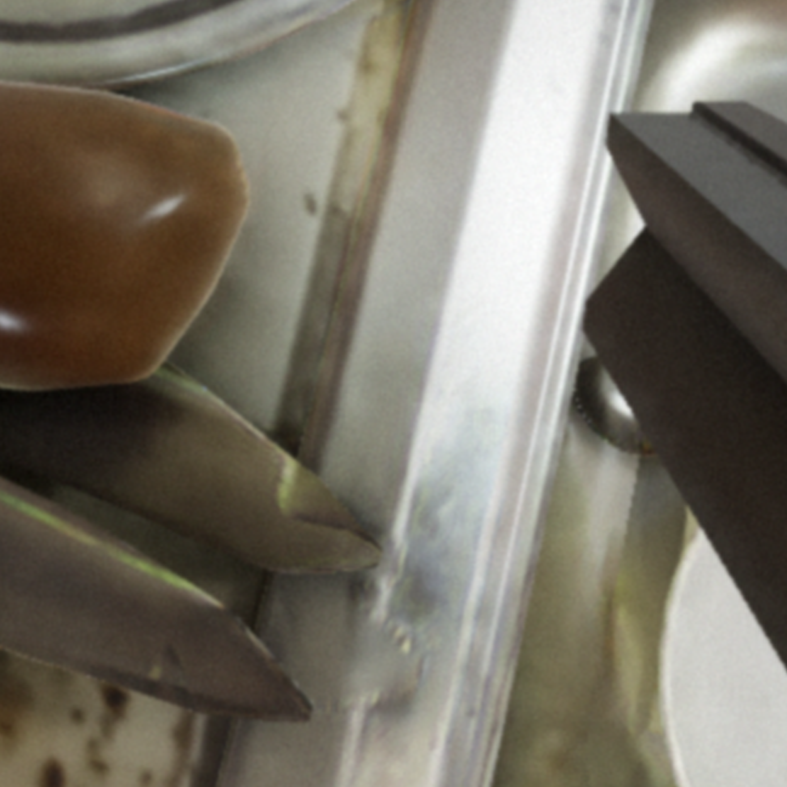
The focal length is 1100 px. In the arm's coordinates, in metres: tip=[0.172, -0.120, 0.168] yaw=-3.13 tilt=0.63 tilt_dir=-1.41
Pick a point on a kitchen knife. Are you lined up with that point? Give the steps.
Kitchen knife: pixel (127, 606)
Spot straight below the gripper: (304, 369)
Offset right in the image ≈ -0.031 m
Offset up in the image ≈ -0.048 m
Image right, in the arm's axes = (cos(yaw), sin(yaw)) = (cos(-3.13), sin(-3.13)) = (-1.000, -0.012)
Image up, in the arm's axes = (-sin(yaw), cos(yaw)) = (0.012, -1.000)
Move = offset right * image right + offset up * image up = -0.031 * (-1.000, -0.012) + (-0.048) * (0.012, -1.000) = (0.030, 0.048) m
Target = tip + move = (0.172, -0.120) + (0.030, 0.048) = (0.202, -0.072) m
Distance to move = sqrt(0.030^2 + 0.048^2) = 0.057 m
Lined up (within 0.02 m)? 0.057 >= 0.02, so no
